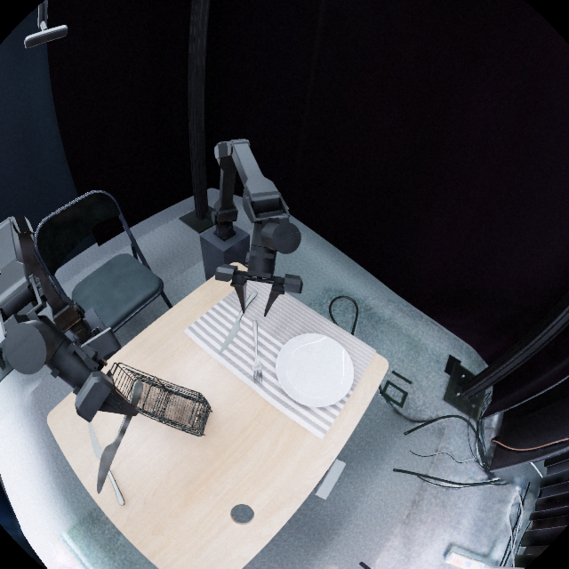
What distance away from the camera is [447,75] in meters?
0.636

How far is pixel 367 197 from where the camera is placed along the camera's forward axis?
1.284 m

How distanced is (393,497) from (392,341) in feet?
2.927

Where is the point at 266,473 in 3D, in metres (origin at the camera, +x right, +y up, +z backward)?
(-0.040, -0.411, -0.452)

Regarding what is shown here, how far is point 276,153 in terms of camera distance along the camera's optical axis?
1591mm

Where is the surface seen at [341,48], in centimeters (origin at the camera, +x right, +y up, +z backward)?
(28.7, 118.1, -87.4)

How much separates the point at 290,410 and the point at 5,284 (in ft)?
2.001

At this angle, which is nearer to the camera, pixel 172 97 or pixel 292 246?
pixel 292 246

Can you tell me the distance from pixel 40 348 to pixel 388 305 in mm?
1724

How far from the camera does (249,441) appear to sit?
49.7cm

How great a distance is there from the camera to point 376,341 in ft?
4.640

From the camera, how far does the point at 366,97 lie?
0.973 metres

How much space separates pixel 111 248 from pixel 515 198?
2.509 meters

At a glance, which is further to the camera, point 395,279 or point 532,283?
point 395,279

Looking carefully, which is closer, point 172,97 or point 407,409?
point 407,409

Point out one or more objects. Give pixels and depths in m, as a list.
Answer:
- white round plate [316, 366]: 0.636 m
- silver utensil [108, 458]: 0.270 m
- black wire cutlery holder [204, 420]: 0.480 m

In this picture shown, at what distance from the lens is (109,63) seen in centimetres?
77.1

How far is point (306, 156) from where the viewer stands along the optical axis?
1.439 metres
